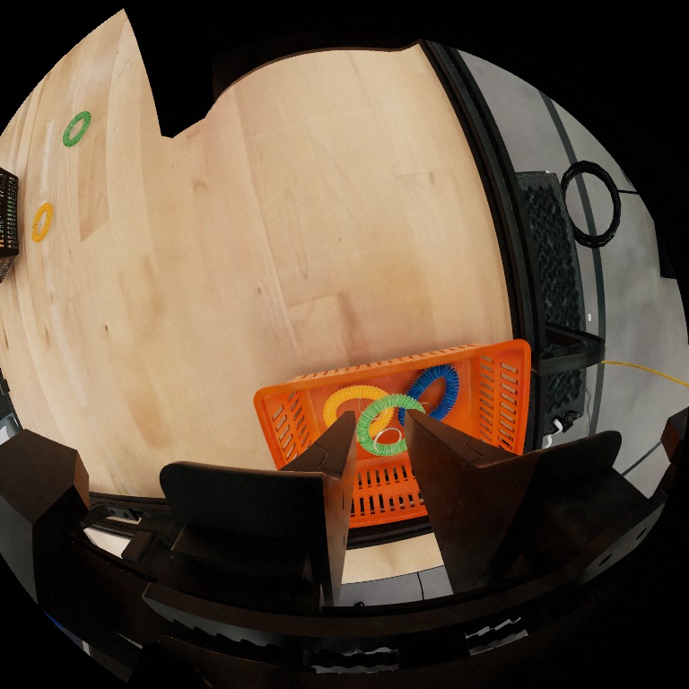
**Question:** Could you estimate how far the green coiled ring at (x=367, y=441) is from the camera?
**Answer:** 184 mm.

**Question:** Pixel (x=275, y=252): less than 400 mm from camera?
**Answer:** Yes.

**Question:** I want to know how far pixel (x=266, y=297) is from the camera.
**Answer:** 183 mm.

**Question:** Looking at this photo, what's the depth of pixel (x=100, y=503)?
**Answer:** 223 mm.

